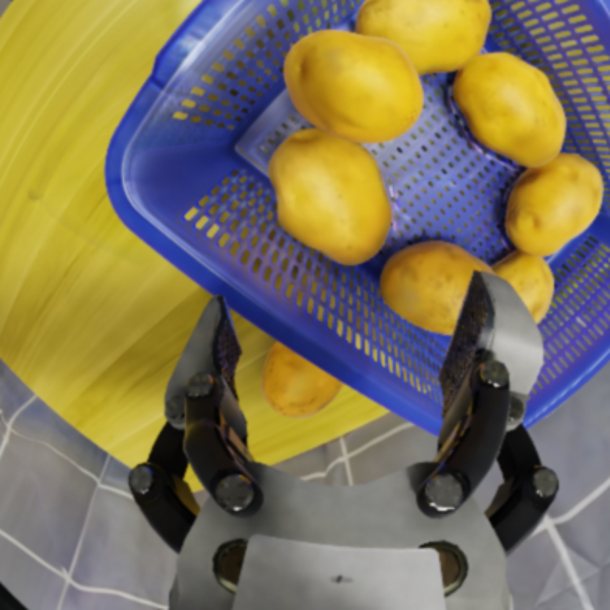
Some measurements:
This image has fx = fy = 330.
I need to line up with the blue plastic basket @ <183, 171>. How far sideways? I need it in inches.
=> 3.4 inches to the left
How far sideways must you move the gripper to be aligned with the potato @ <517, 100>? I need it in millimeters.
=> 102 millimeters to the right
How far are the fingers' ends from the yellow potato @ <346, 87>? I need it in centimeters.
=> 8.4 centimeters
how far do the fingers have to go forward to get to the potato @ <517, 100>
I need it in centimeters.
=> 9.4 centimeters
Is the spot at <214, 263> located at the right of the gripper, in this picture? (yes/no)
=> no
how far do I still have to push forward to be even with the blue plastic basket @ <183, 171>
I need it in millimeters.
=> 63 millimeters
